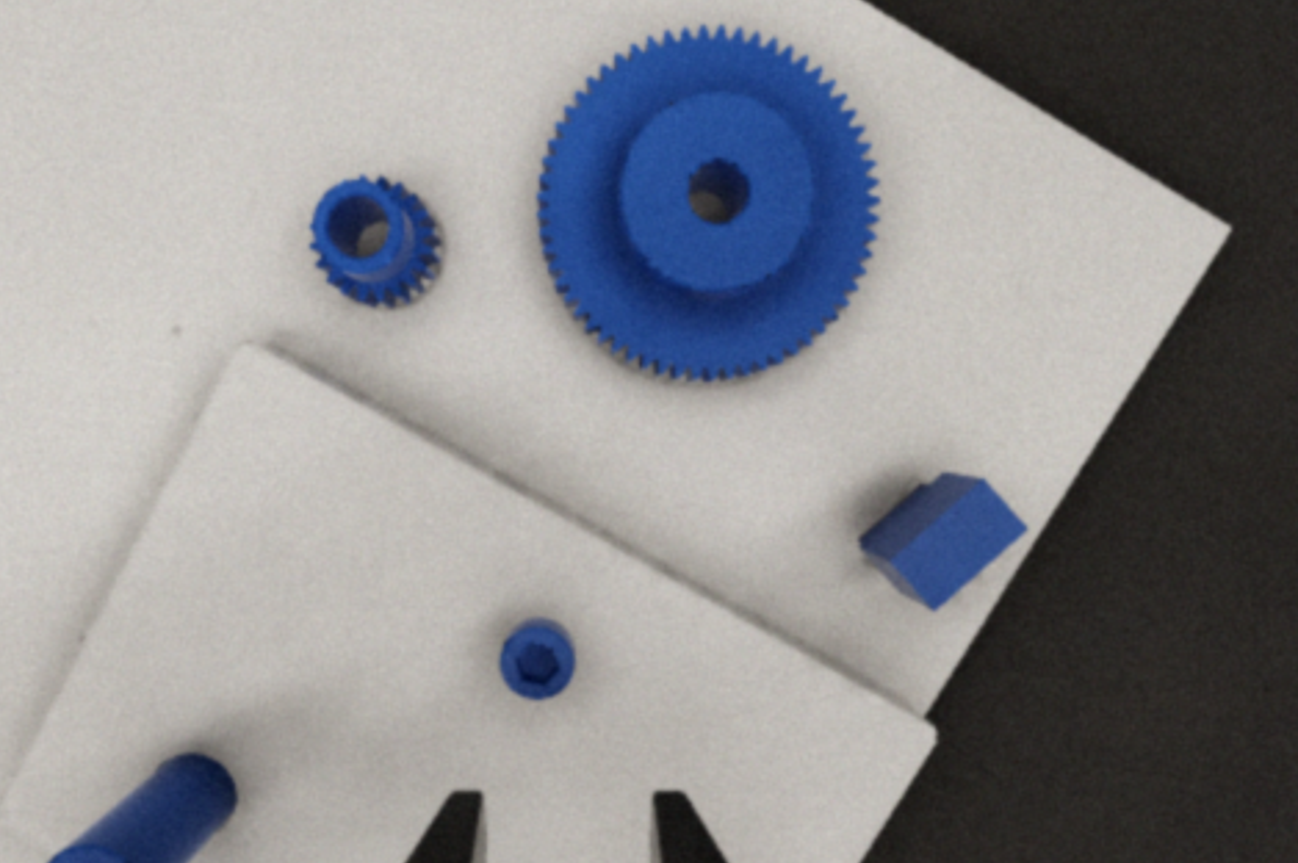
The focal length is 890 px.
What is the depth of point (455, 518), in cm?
16.5
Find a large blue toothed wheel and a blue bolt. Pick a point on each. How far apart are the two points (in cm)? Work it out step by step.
Large blue toothed wheel: at (809, 253), depth ~ 16.3 cm
Blue bolt: at (532, 648), depth ~ 15.7 cm
Difference across the image ~ 8.8 cm
Depth difference = 16.3 - 15.7 = 0.6 cm
Straight-line distance = sqrt(difference across the image**2 + depth difference**2) = sqrt(8.8**2 + 0.6**2) = 8.8 cm
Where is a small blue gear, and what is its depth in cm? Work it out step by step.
Position in the image: (405, 225)
Edges: (321, 198), (420, 277)
Size in pixels = sqrt((420 - 321)**2 + (277 - 198)**2) = 127 px
Real size ~ 2.4 cm
Distance from the camera = focal length * real size / size in pixels = 890 * 2.4 / 127 = 16.8 cm
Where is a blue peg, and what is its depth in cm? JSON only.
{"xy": [172, 814], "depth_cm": 15.0}
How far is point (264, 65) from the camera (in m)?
0.169
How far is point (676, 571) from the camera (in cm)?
17.9
